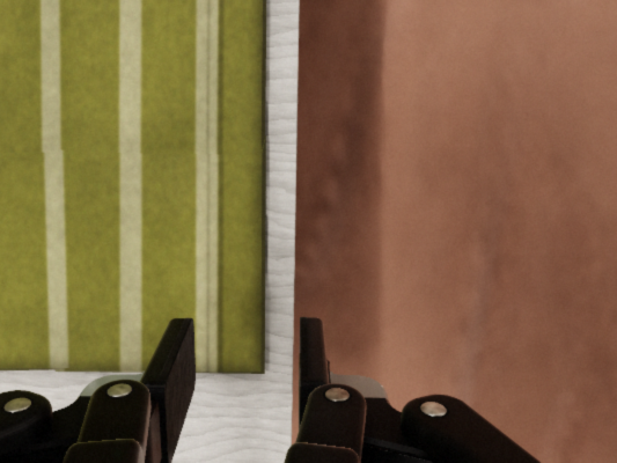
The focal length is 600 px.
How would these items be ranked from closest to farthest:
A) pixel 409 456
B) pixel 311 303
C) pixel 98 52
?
pixel 409 456, pixel 98 52, pixel 311 303

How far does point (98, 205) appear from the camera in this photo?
7.87 inches

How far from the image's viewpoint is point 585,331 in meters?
0.316

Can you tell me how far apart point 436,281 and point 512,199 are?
5.7 centimetres

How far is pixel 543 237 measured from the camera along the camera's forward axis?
31.2 centimetres

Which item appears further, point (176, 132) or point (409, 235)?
point (409, 235)

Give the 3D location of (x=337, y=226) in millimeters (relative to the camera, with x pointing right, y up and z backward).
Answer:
(15, 3, -309)

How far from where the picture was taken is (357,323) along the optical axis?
0.312 metres

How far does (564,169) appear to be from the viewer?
0.310m

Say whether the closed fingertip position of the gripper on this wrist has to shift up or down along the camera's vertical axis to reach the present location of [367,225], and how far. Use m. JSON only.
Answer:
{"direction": "up", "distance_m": 0.037}

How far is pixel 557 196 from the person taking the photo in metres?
0.311

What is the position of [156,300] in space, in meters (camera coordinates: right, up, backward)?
(-0.051, -0.023, -0.201)

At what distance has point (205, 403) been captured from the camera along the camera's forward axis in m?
0.207

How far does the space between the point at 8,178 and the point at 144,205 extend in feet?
0.153

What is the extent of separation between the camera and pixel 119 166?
0.655ft

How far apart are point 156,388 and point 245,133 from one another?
9.8cm

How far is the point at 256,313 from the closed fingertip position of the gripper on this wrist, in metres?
0.034

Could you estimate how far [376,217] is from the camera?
1.015 feet

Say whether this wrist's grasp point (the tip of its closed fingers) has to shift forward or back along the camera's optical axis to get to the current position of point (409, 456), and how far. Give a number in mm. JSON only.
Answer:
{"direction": "back", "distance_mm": 55}

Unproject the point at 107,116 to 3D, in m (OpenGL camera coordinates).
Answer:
(-0.068, 0.039, -0.199)

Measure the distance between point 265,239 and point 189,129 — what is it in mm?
45

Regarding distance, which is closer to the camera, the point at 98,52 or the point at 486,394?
the point at 98,52

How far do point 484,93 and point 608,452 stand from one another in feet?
0.644

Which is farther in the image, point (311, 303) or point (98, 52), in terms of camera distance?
point (311, 303)

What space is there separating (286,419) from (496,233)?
16.1cm

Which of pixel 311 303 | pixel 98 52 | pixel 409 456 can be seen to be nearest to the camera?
pixel 409 456

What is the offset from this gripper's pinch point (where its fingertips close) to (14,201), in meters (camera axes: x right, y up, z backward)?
(-0.082, 0.043, -0.031)
